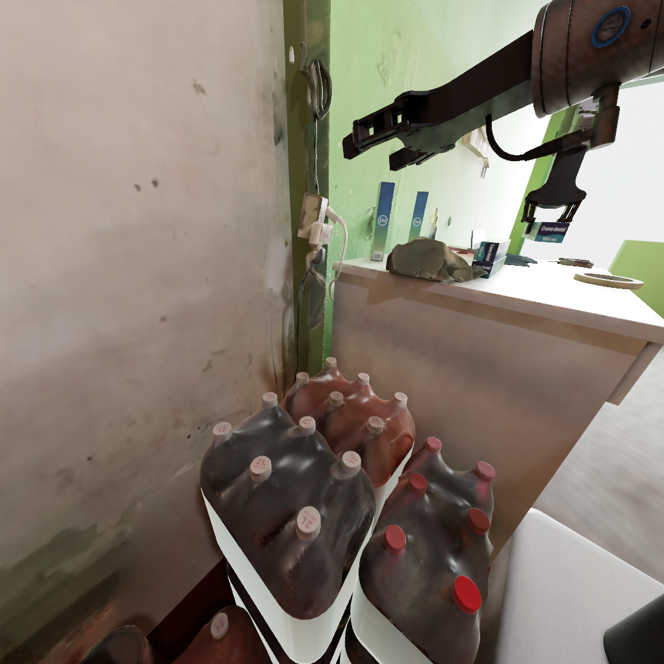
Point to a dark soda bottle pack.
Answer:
(296, 496)

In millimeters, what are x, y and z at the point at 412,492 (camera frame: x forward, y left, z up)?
(399, -133, -265)

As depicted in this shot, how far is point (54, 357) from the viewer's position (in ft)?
1.122

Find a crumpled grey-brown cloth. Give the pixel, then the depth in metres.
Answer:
(430, 257), 0.458 metres

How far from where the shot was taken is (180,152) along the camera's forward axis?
14.96 inches

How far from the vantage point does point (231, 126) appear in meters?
0.422

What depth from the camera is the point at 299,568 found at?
0.291 m

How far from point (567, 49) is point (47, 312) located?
56.7 centimetres

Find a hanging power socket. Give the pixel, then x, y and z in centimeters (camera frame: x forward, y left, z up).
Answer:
[316, 229], at (47.7, 3.2, 20.3)

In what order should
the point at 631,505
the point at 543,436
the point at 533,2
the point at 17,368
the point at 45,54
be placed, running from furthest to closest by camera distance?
the point at 533,2, the point at 631,505, the point at 543,436, the point at 17,368, the point at 45,54

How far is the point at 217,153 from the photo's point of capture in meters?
0.418

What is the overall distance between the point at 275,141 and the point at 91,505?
775 mm

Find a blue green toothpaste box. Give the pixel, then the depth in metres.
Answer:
[544, 229], 0.429 metres

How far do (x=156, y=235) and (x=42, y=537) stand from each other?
0.530 metres

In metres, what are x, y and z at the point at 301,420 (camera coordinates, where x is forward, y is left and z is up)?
(0.436, 0.055, -0.161)

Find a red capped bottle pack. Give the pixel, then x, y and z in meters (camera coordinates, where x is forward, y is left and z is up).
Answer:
(418,539), at (0.355, -0.127, -0.306)

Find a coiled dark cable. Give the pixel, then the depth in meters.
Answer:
[319, 69], 0.429 meters

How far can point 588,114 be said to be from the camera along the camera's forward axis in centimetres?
35.2

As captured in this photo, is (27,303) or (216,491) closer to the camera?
(27,303)

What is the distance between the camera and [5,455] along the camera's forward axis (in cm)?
33.4

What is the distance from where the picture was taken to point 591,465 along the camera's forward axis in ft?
3.822

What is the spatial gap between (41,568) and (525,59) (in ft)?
2.880

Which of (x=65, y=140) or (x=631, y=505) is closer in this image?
(x=65, y=140)
